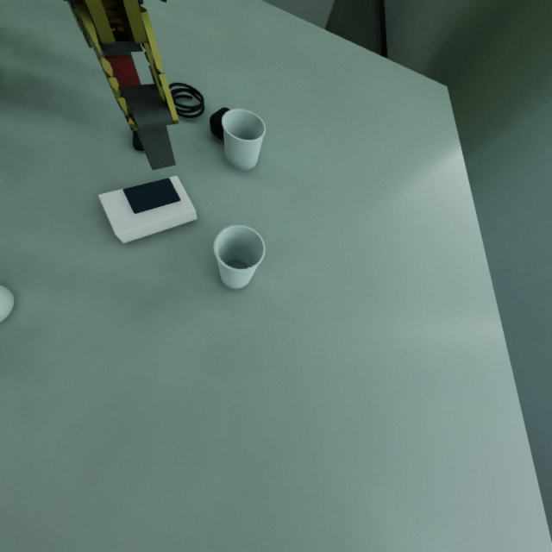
Input: Let me know whether the small white cup at pixel [240, 128] exceeds 6 inches in width. (Y/N)
Output: N
Input: Could you estimate how far the small white cup at pixel [240, 128] is from the camera (inches)? A rough figure will do. Reply in plain English.
Output: The camera sees the small white cup at pixel [240, 128] at a depth of 14 inches.
